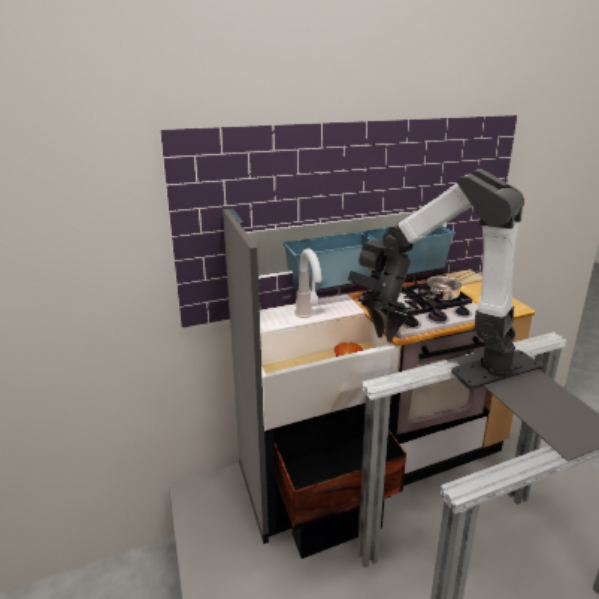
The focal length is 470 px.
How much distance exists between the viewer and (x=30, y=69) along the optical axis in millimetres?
898

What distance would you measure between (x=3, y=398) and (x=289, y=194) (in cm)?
85.2

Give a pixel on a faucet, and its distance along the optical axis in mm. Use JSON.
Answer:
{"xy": [306, 254], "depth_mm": 1166}

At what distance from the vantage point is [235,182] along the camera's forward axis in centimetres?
113.6

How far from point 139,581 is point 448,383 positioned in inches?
41.32

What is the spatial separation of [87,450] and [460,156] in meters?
1.33

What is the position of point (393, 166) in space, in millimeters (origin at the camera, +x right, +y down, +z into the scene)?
(267, -378, 1264)

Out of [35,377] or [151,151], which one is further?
[35,377]

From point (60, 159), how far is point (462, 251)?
1165 millimetres

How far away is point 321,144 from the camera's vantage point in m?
1.16

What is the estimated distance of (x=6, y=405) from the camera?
1.21 meters

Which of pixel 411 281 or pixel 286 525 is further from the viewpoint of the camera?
pixel 411 281

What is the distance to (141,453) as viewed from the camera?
1413 mm

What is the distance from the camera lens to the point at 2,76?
0.89 metres

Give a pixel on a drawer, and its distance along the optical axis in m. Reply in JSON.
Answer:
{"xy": [330, 463], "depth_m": 1.321}

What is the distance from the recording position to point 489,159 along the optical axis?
1362 millimetres

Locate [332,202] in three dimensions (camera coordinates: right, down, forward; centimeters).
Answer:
(9.2, -27.1, 125.0)

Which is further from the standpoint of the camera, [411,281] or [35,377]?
[411,281]

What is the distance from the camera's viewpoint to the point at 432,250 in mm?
1385
